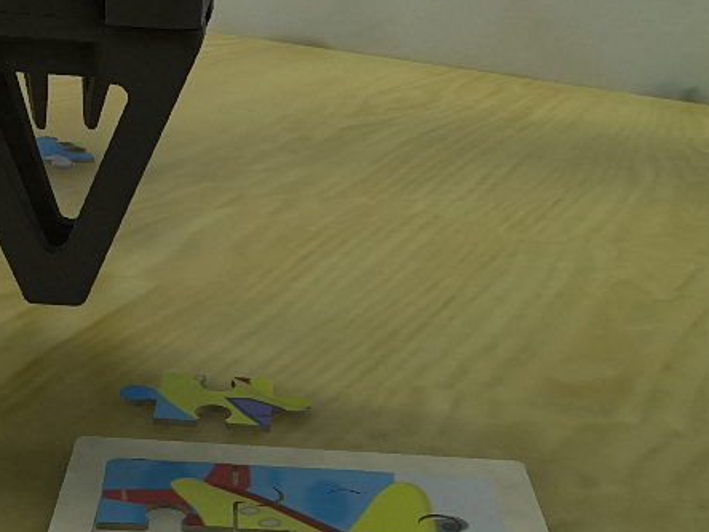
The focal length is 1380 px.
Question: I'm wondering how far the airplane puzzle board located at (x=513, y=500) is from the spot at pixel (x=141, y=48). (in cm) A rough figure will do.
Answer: 13 cm.

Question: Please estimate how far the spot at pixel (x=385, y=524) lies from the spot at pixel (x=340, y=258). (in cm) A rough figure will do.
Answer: 20 cm.

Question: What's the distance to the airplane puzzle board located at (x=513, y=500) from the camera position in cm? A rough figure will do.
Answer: 32 cm.

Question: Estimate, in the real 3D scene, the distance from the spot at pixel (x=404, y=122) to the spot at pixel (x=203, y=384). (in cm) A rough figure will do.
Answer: 37 cm.

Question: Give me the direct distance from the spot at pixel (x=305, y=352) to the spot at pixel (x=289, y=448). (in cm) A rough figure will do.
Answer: 7 cm.

